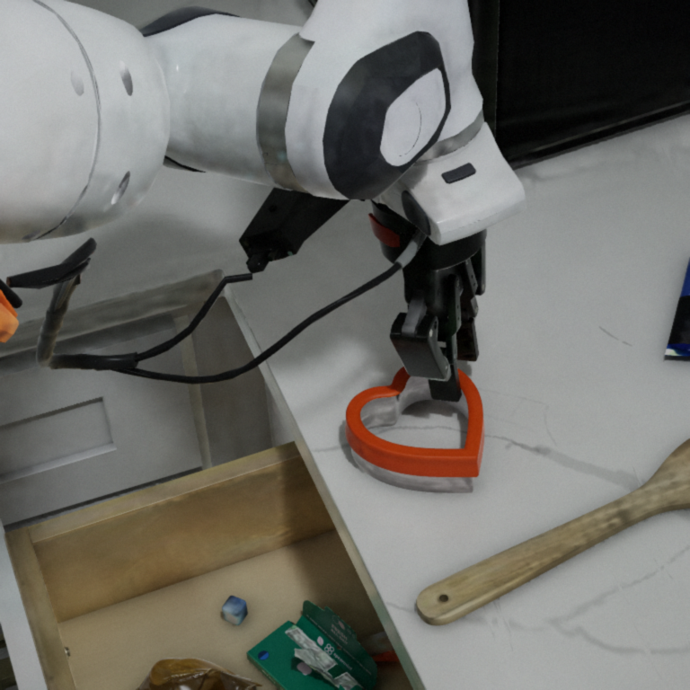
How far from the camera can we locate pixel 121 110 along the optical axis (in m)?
0.671

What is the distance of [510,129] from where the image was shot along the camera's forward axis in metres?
1.319

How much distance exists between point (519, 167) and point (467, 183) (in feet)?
1.379

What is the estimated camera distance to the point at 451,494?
1.090m

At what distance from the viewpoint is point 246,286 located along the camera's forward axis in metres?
1.263

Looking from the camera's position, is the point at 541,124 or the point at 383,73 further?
the point at 541,124

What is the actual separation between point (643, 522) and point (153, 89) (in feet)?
1.726

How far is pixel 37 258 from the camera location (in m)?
1.303

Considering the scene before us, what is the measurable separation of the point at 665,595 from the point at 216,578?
41.8cm

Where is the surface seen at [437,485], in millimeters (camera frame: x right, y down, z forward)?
(65, 99, 1086)

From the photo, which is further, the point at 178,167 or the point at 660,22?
the point at 660,22

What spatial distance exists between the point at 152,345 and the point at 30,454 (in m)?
0.156

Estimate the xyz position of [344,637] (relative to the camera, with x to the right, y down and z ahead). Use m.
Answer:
(0.000, 0.228, 1.207)

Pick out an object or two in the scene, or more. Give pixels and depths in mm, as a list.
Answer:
- heart shaped container (404,392): 1141 mm
- small blue block (234,605): 1244 mm
- wooden spoon (578,533): 1047 mm

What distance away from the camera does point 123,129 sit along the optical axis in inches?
26.51

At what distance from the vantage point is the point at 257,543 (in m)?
1.292

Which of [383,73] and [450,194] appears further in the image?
[450,194]

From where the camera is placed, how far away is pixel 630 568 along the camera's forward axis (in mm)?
1035
